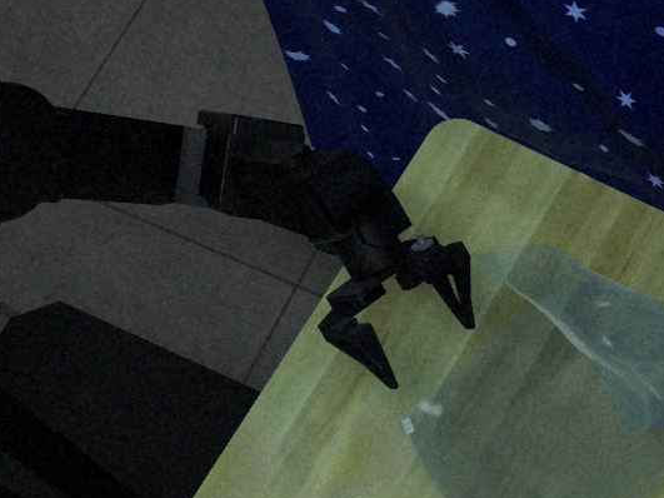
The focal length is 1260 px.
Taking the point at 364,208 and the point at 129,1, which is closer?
the point at 364,208

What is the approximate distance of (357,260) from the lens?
1.141 metres

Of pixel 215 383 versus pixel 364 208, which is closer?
pixel 364 208

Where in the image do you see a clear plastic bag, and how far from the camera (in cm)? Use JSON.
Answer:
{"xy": [549, 407], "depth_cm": 146.0}

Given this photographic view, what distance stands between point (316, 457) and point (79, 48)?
1459mm

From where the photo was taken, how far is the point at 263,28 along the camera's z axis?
263.5 centimetres

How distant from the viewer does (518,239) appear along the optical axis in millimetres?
1554

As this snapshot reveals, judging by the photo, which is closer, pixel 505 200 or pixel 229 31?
pixel 505 200

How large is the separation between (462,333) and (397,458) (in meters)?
0.171

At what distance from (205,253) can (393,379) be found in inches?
52.17

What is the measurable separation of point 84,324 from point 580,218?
938 millimetres

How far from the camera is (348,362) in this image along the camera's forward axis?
151.7 centimetres

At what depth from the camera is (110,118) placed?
1.239 metres

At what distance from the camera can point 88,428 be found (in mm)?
2056

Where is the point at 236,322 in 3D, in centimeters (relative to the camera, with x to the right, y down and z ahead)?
(-17.7, 13.7, 237.1)

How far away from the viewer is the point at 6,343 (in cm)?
213.7

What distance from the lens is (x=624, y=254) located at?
1527 millimetres

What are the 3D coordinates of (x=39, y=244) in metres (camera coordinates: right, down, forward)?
(-0.566, -0.008, 2.493)
